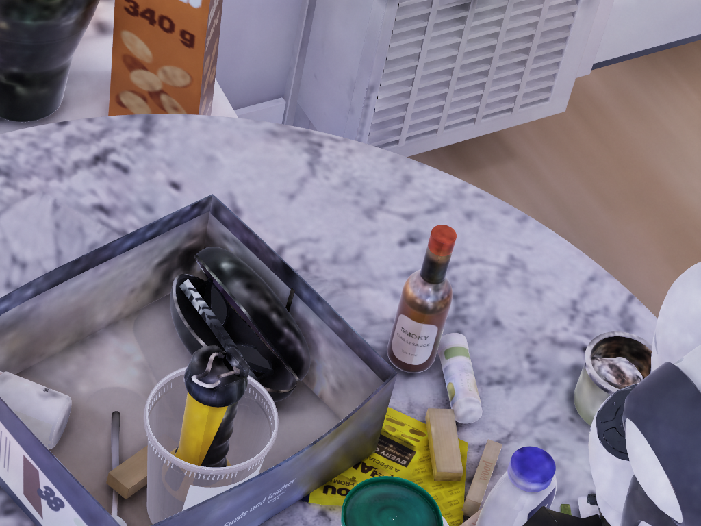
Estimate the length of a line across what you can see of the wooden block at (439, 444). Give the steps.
Real size ~ 2.8 cm
Opposite edges: (429, 446), (458, 442)
Size in the image = sqrt((458 - 429)**2 + (446 - 442)**2) = 29 px
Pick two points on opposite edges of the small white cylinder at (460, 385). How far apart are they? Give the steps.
Real size ~ 9.4 cm
Opposite edges: (449, 333), (469, 423)
Size in the image = sqrt((469 - 449)**2 + (423 - 333)**2) = 92 px
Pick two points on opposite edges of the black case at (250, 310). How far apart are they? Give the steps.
Real size ~ 15.3 cm
Opposite edges: (209, 247), (297, 382)
Size in the image = sqrt((297 - 209)**2 + (382 - 247)**2) = 161 px
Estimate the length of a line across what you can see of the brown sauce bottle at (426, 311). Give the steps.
Real size ~ 4.8 cm
Opposite edges: (398, 303), (447, 317)
Size in the image = sqrt((447 - 398)**2 + (317 - 303)**2) = 51 px
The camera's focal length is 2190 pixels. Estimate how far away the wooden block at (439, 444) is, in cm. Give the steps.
Distance = focal length * real size / size in the image = 2190 * 2.8 / 29 = 211.4 cm
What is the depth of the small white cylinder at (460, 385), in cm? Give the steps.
Distance = focal length * real size / size in the image = 2190 * 9.4 / 92 = 223.8 cm
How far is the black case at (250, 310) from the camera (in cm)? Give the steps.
Distance = focal length * real size / size in the image = 2190 * 15.3 / 161 = 208.1 cm
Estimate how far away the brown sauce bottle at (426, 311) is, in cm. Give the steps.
Distance = focal length * real size / size in the image = 2190 * 4.8 / 51 = 206.1 cm
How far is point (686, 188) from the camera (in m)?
3.467
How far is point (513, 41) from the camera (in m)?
3.164
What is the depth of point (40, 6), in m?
2.275
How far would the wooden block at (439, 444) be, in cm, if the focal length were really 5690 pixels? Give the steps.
Distance = focal length * real size / size in the image = 5690 * 2.8 / 29 = 549.4 cm
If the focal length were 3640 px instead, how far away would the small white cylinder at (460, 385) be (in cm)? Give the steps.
Distance = focal length * real size / size in the image = 3640 * 9.4 / 92 = 371.9 cm
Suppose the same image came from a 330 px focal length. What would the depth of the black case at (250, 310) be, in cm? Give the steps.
Distance = focal length * real size / size in the image = 330 * 15.3 / 161 = 31.4 cm
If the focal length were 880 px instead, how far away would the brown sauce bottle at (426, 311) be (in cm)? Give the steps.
Distance = focal length * real size / size in the image = 880 * 4.8 / 51 = 82.8 cm
